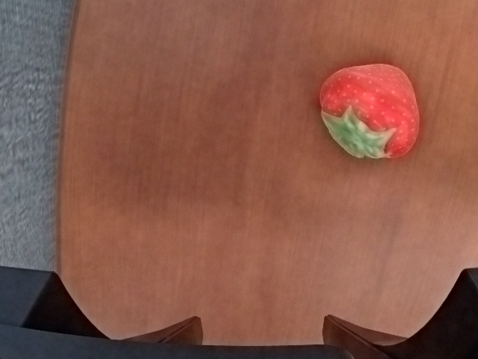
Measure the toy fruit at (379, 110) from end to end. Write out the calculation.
Physical span ≈ 3.7 cm
Opposite edges: (322, 118), (417, 106)
Apparent span = √((417 - 322)² + (118 - 106)²) = 96 px
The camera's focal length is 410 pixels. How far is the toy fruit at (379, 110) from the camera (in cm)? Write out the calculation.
Depth = focal length · physical span / apparent span = 410 · 3.7 / 96 = 15.8 cm
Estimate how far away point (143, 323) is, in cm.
21.5
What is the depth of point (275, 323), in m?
0.21
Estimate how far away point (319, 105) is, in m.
0.18
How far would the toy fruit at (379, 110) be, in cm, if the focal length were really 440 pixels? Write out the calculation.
Depth = focal length · physical span / apparent span = 440 · 3.7 / 96 = 17.0 cm
